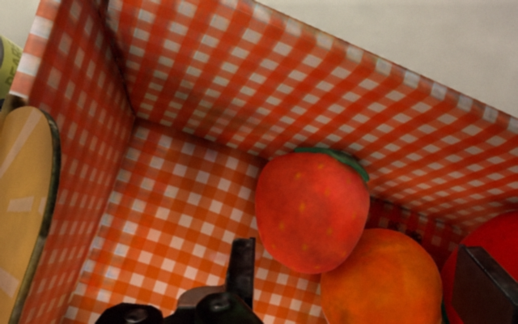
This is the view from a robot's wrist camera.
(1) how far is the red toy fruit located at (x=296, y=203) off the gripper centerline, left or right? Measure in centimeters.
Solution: left 1.7 centimeters
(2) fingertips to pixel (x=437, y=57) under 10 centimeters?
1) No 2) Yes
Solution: 1) No
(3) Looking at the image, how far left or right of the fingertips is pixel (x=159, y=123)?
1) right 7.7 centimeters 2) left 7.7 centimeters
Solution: 2) left 7.7 centimeters
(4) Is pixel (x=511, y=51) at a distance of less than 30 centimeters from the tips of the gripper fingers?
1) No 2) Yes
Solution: 2) Yes
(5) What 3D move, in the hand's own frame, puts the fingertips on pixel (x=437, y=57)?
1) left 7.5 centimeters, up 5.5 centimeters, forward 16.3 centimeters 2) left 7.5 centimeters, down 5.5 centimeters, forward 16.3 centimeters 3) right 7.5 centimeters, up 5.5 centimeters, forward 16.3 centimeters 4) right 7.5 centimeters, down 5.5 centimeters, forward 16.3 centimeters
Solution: 3) right 7.5 centimeters, up 5.5 centimeters, forward 16.3 centimeters
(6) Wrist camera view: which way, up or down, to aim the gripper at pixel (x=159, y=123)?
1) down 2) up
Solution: 2) up
